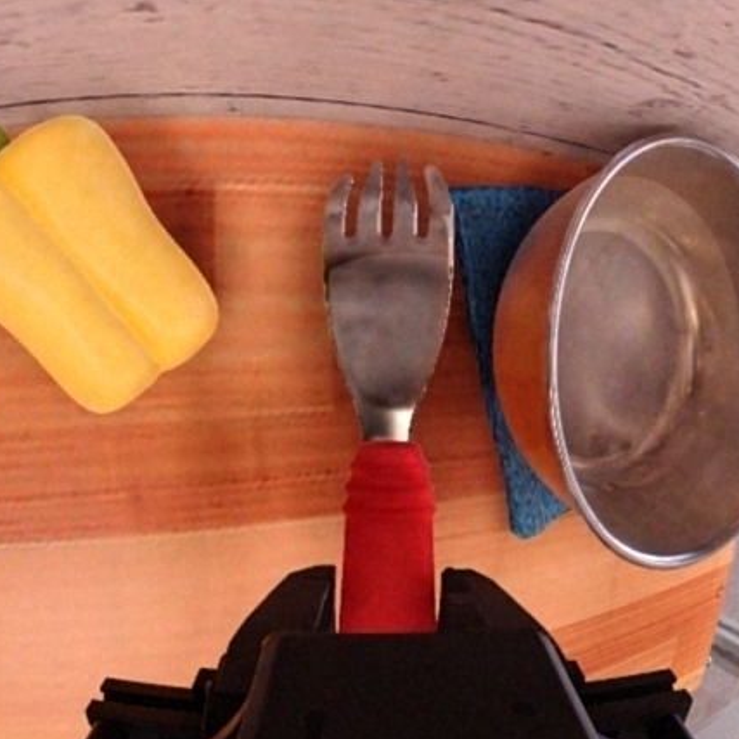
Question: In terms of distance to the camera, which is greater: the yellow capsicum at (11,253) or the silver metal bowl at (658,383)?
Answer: the silver metal bowl

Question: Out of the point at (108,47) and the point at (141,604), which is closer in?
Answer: the point at (108,47)

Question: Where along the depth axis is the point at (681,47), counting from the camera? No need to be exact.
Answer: 8 centimeters

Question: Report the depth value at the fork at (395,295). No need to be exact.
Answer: 10 centimeters

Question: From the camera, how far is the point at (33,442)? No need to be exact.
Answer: 12 centimeters

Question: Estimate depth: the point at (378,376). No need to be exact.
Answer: 11 centimeters

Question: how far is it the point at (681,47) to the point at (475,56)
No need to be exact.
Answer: 4 centimeters

